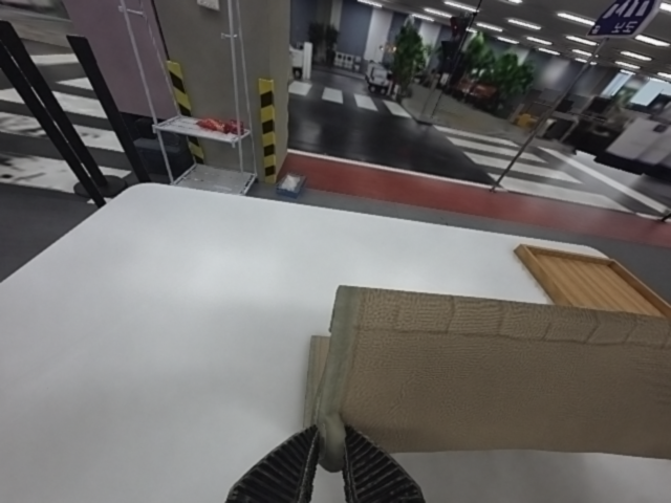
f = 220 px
Please report the distance between the lens and the wooden tray @ (520, 248). In inches, please.
Answer: Approximately 20.1 inches
Depth of the rack @ (198, 131) from the viewer, in inches?
Answer: Approximately 60.2 inches
Which one's further back, the beige towel @ (588, 390) or the post @ (111, 112)?
Answer: The post
What is the true 3D distance from the rack @ (198, 131) to the wooden tray @ (520, 248), in inches?
Answer: Approximately 76.0 inches
